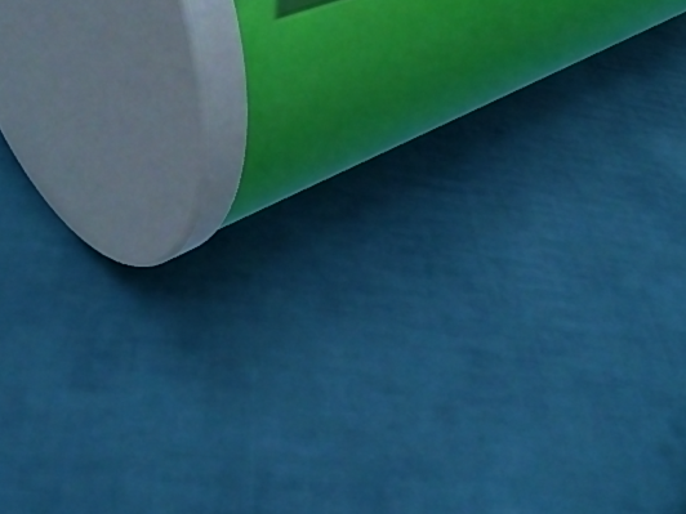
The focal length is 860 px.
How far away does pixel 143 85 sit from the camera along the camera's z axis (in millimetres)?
95

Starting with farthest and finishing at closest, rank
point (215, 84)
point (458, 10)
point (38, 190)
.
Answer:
point (38, 190) > point (458, 10) > point (215, 84)

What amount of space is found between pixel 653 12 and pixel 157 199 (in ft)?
0.35

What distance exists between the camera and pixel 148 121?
97 mm

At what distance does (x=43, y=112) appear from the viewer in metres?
0.12

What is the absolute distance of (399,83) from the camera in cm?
11.1

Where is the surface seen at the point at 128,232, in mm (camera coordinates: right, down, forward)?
(-29, -3, 114)

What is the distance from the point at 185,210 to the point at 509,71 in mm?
61

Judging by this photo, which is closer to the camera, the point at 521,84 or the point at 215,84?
the point at 215,84

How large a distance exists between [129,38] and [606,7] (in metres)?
0.09

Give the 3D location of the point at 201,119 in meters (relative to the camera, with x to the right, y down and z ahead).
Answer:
(-0.015, -0.014, 0.089)

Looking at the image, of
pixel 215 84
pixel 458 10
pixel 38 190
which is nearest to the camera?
pixel 215 84

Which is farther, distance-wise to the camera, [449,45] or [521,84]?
[521,84]

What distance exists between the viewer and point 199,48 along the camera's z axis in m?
0.09

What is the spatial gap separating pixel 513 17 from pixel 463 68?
11 mm

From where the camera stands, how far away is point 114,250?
4.72 inches

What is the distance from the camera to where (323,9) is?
0.10m

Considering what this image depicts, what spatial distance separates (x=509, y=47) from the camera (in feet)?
0.41

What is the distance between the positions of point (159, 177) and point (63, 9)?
24 mm

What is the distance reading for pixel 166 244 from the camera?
0.349 feet

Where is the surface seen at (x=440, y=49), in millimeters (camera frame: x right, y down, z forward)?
(13, -28, 113)

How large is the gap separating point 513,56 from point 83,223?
69 millimetres
